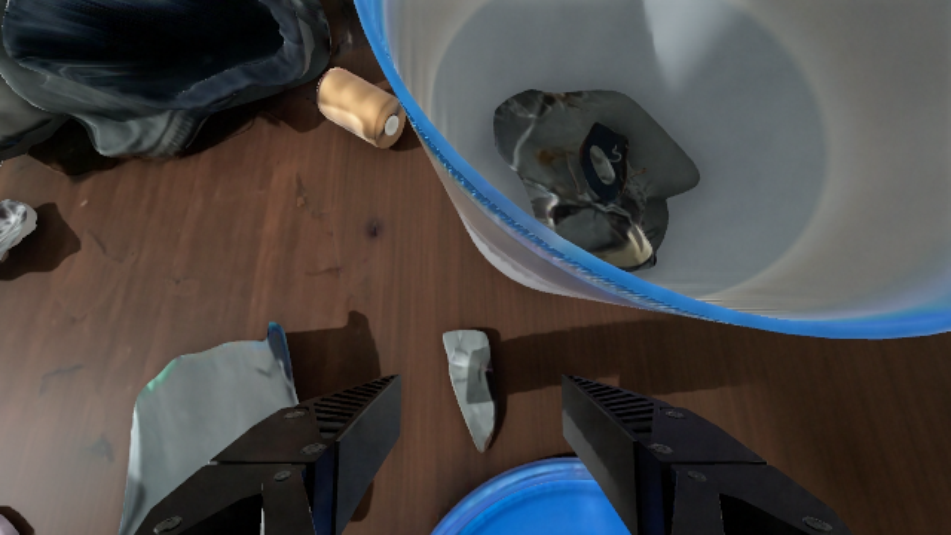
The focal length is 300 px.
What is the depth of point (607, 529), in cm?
15.4
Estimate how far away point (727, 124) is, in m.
0.155
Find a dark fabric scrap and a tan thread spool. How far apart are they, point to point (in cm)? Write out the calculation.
Dark fabric scrap: pixel (617, 156), depth ≈ 16.9 cm
Tan thread spool: pixel (357, 110), depth ≈ 18.6 cm
Offset in the image plane ≈ 15.5 cm
Depth offset = 18.6 - 16.9 = 1.7 cm
Straight-line distance = sqrt(offset in the image plane^2 + depth offset^2) = sqrt(15.5^2 + 1.7^2) = 15.6 cm
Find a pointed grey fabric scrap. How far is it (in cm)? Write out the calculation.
Pixel: (480, 403)
Opposite edges: (463, 330), (487, 448)
Apparent size = sqrt((487 - 463)^2 + (448 - 330)^2) = 120 px
Physical size ≈ 6.4 cm
Distance = focal length * physical size / apparent size = 300 * 6.4 / 120 = 16.0 cm
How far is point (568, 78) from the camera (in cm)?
19.1
